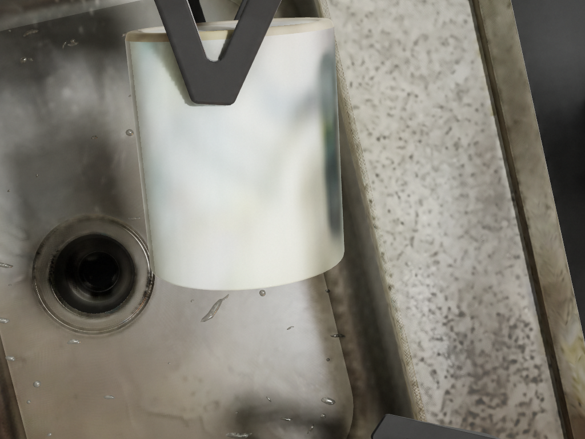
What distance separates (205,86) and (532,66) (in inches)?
38.21

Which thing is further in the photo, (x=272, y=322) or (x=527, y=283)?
(x=272, y=322)

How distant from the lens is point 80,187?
65.9 centimetres

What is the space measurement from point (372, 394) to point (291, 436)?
7.1 centimetres

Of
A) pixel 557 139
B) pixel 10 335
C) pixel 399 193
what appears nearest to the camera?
pixel 399 193

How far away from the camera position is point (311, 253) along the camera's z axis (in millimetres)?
324

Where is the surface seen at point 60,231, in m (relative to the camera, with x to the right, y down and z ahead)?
(-0.176, 0.009, 0.661)

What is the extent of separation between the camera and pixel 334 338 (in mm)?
671

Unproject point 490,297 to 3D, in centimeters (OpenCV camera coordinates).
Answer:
(12.3, 4.8, 54.0)

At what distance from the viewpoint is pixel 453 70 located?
534mm

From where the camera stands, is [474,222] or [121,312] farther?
[121,312]

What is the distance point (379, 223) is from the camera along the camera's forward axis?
53.3 cm

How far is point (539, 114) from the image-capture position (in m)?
1.184

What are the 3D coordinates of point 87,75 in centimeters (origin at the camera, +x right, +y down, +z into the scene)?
(-15.3, -10.8, 65.3)

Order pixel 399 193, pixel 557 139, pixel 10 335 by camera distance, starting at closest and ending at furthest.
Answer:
pixel 399 193 < pixel 10 335 < pixel 557 139

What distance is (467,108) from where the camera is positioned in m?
0.536

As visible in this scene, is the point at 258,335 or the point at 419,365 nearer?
the point at 419,365

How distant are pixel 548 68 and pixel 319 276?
0.659 m

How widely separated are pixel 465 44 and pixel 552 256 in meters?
0.140

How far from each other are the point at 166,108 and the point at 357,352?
40.1 centimetres

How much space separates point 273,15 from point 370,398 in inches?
17.40

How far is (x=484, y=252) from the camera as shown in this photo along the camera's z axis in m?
0.539

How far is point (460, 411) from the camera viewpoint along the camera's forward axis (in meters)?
0.540
